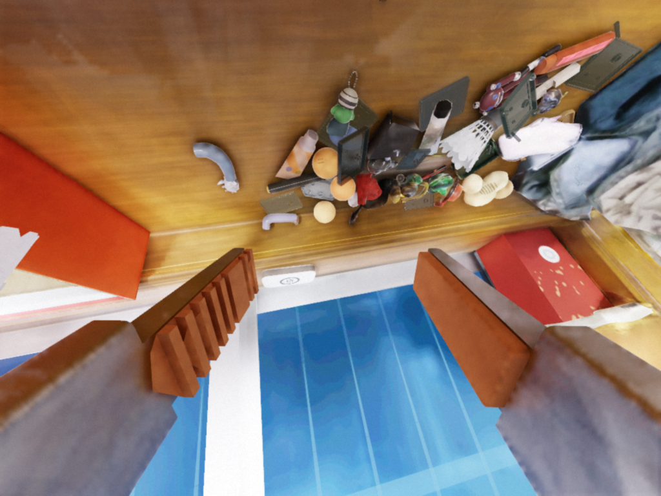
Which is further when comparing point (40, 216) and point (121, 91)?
point (40, 216)

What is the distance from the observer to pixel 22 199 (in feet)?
0.641

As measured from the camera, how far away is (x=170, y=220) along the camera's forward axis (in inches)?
13.13

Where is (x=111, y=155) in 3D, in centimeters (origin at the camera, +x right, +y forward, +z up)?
(-24.1, 22.7, 10.1)

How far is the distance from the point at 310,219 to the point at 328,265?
9.3 cm

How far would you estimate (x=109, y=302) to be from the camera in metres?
0.290

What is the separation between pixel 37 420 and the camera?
21 millimetres

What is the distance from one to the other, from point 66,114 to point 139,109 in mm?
61

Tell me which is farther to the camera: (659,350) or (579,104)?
(659,350)

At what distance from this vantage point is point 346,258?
37.9 centimetres

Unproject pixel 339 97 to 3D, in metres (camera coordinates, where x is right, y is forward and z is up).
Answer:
(0.009, 0.205, 0.150)

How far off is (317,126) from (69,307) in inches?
16.20

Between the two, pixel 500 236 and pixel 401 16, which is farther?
pixel 500 236

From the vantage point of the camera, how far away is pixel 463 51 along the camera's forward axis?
0.206 metres

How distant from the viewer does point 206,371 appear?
0.144ft

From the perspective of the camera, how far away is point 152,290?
0.339 m

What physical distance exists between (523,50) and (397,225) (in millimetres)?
251
